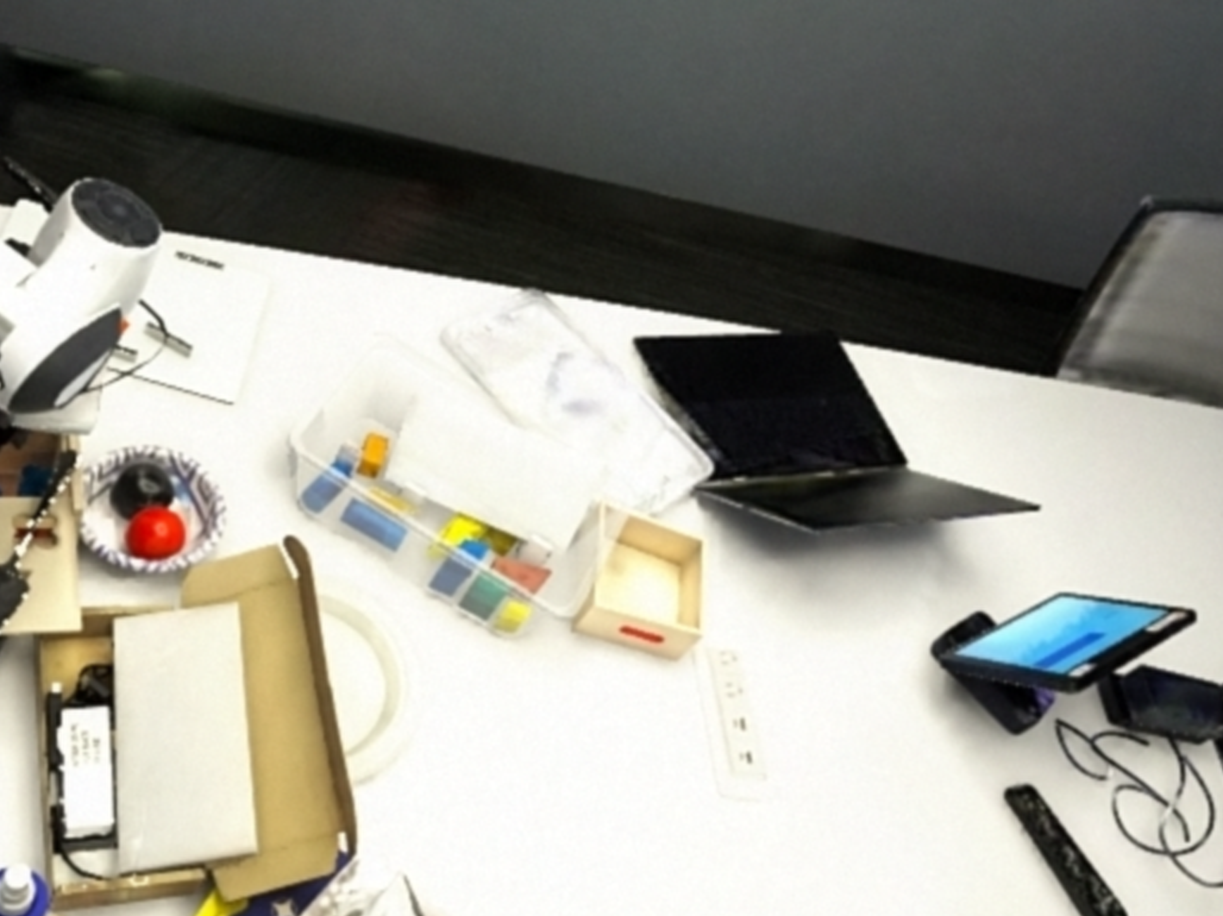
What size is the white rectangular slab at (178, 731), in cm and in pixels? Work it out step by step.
Physical size ≈ 23.3 cm
Edge pixels: (169, 612), (189, 865)
Size in pixels = √((189 - 169)² + (865 - 612)²) = 254 px
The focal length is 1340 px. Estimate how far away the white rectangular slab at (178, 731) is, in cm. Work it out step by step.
Distance from the camera = focal length · physical size / size in pixels = 1340 · 23.3 / 254 = 122.9 cm
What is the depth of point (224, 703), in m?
1.19
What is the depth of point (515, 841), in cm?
128.9
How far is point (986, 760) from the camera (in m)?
1.55
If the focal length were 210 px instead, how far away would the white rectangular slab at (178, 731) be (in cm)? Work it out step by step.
Distance from the camera = focal length · physical size / size in pixels = 210 · 23.3 / 254 = 19.3 cm
